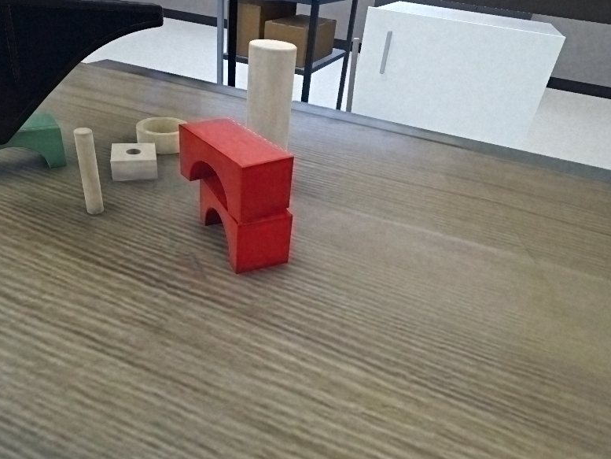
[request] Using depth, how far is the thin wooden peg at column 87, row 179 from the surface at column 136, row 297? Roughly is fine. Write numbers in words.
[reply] Eight centimetres.
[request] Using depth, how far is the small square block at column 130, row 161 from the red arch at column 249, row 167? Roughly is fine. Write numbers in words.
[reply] Thirteen centimetres.
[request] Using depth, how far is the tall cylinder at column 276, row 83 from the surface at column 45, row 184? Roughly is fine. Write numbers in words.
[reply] Sixteen centimetres.
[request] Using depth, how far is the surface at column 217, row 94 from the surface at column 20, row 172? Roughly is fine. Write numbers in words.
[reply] Twenty-four centimetres.
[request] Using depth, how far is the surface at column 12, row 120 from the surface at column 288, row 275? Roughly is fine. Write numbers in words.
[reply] Eighteen centimetres.
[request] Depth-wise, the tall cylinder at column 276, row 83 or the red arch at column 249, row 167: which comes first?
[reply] The red arch.
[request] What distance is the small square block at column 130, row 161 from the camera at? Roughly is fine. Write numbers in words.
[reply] Twenty-nine centimetres.
